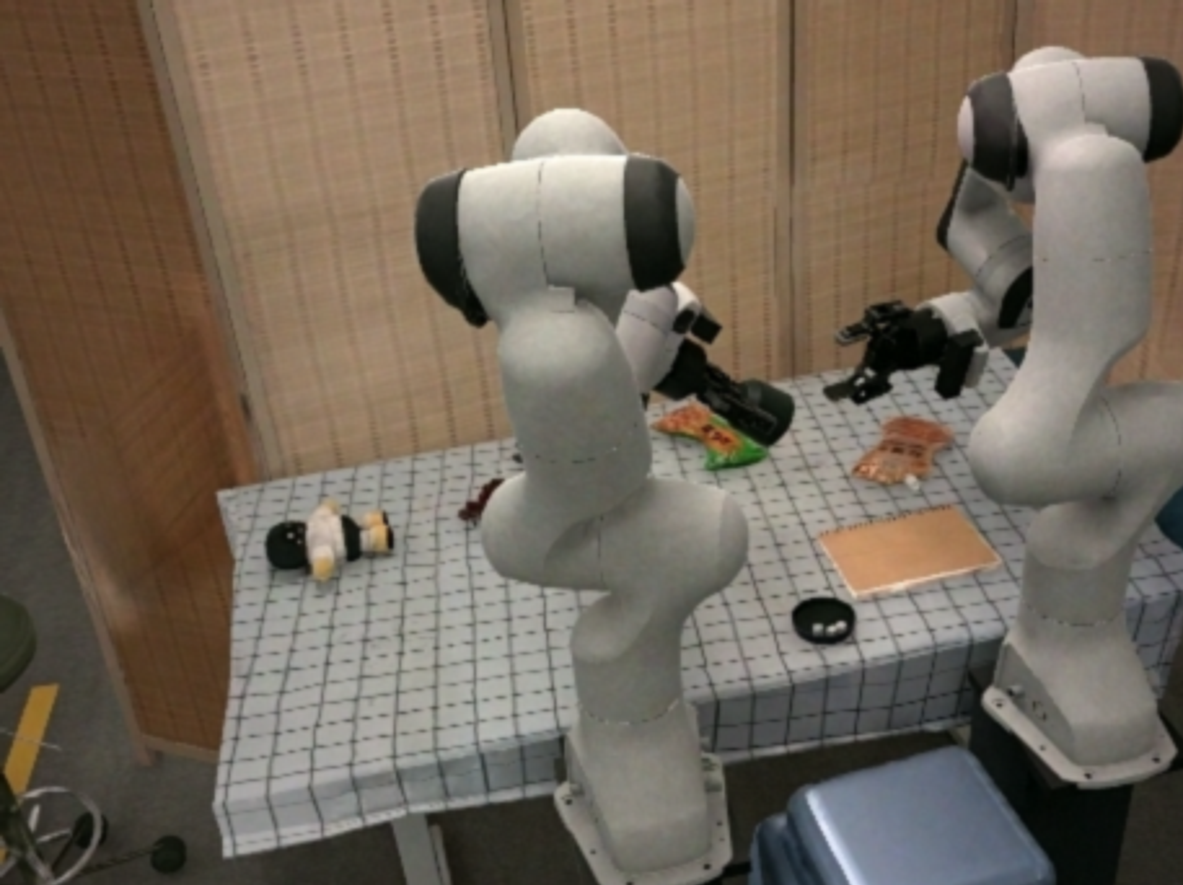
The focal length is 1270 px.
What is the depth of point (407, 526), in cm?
186.4
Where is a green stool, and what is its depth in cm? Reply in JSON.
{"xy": [14, 824], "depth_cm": 210.5}
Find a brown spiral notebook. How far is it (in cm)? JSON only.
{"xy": [925, 534], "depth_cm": 174.7}
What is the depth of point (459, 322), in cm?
203.0
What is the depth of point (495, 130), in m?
1.907
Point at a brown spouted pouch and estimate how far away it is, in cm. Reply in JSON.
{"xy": [915, 451], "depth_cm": 191.0}
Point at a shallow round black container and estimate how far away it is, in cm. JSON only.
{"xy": [829, 614], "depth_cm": 162.1}
